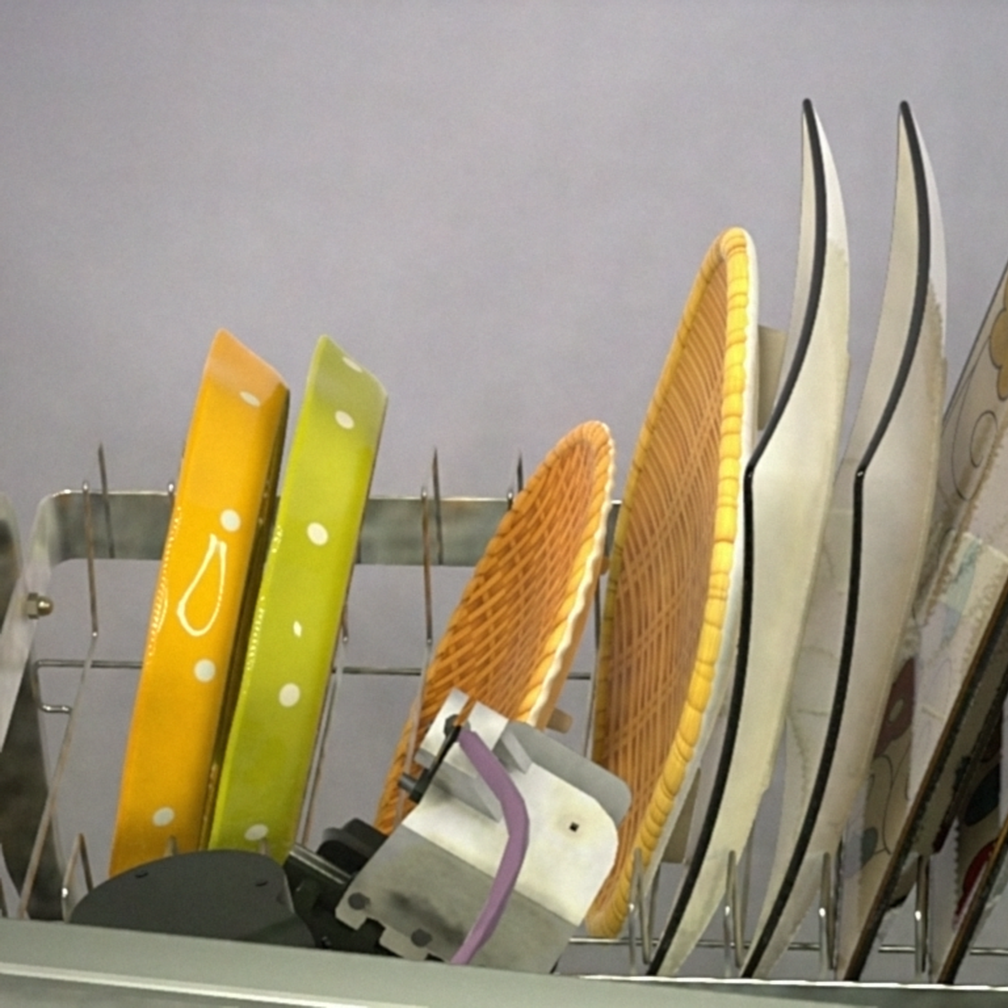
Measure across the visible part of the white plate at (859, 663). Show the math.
Real size ≈ 23.2 cm
Edges: (801, 925), (937, 192)
Size in pixels = √((937 - 801)² + (925 - 192)²) = 746 px
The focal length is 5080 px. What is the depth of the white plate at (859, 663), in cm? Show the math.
Distance from the camera = focal length · real size / size in pixels = 5080 · 23.2 / 746 = 158.0 cm
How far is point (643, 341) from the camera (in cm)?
187.1
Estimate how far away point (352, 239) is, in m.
1.870
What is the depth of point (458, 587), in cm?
195.2
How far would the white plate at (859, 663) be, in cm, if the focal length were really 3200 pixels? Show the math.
Distance from the camera = focal length · real size / size in pixels = 3200 · 23.2 / 746 = 99.5 cm
